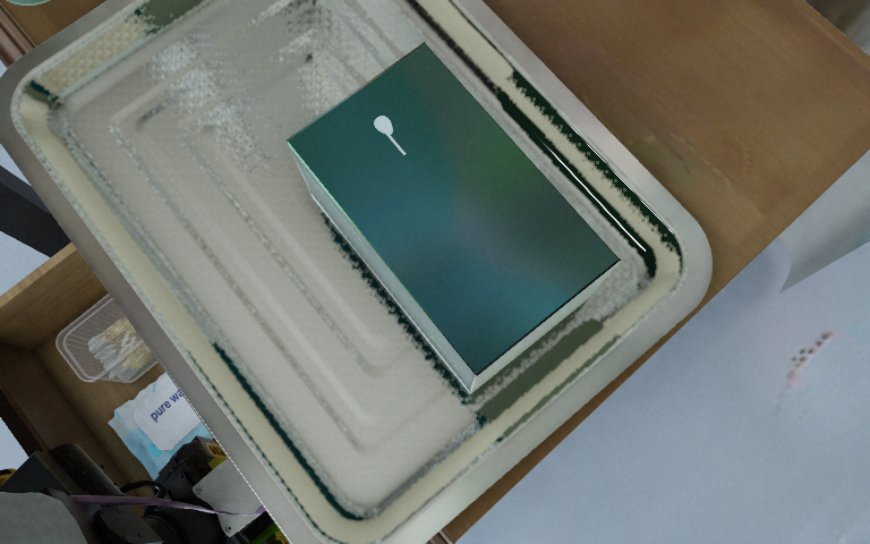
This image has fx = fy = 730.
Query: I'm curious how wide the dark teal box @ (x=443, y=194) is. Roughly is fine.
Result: about 4 in
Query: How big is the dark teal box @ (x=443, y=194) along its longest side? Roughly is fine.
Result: about 6 in
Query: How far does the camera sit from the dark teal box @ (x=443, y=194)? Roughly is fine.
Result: about 13 in
